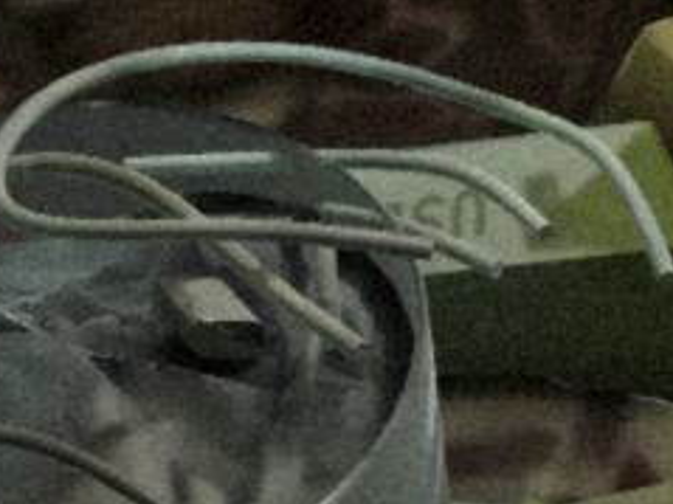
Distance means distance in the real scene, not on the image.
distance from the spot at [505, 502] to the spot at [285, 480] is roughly 11.0 cm
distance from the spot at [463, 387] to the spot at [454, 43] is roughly 10.4 cm
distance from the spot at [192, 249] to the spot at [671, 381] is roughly 12.9 cm
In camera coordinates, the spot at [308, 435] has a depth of 81.3 cm.
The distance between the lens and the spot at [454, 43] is 100.6 cm.
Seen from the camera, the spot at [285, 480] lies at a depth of 80.5 cm.
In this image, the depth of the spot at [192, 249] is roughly 85.0 cm.
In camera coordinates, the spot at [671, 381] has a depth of 93.5 cm.
